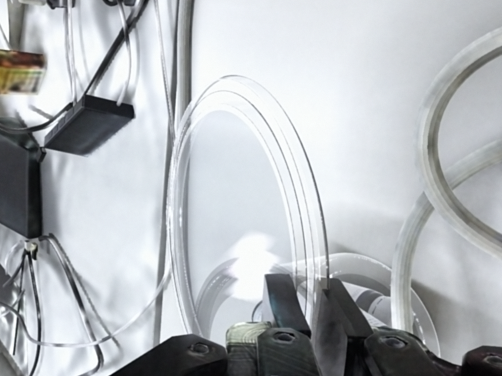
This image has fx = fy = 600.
Measured against the claw, the black box near (76,124) lies left.
The black box near (76,124) lies ahead of the gripper tips, along the gripper axis, by 378 mm.
